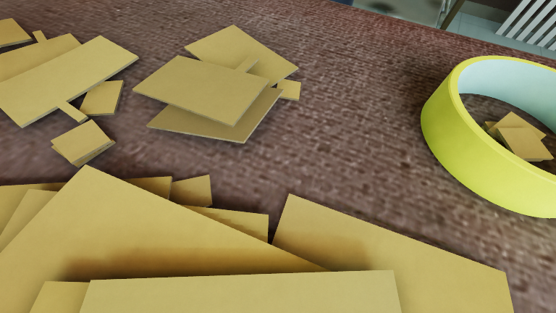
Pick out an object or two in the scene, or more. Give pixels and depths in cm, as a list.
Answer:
- small yellow cardboard rectangle (88, 132): 10.6 cm
- yellow tape roll (510, 75): 13.0 cm

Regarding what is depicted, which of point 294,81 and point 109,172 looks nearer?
point 109,172

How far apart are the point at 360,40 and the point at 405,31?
1.67 inches

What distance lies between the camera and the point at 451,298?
0.263 ft

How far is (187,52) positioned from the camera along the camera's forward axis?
0.495 feet

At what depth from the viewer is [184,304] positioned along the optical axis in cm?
6.2

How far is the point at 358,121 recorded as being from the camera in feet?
0.414

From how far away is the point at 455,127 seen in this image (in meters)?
0.102

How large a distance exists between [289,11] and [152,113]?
0.458ft

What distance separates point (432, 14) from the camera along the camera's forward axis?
1.021 m

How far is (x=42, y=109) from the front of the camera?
0.367ft

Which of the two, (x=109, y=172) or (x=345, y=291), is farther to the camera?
(x=109, y=172)

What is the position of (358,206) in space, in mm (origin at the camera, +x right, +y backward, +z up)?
(35, -99, -22)

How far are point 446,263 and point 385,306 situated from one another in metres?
0.036

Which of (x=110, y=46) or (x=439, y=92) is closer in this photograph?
(x=439, y=92)

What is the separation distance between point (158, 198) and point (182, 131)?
3.8cm

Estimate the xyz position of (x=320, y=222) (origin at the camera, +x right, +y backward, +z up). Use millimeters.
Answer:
(17, -92, -27)

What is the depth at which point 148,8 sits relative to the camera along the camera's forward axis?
0.178 metres
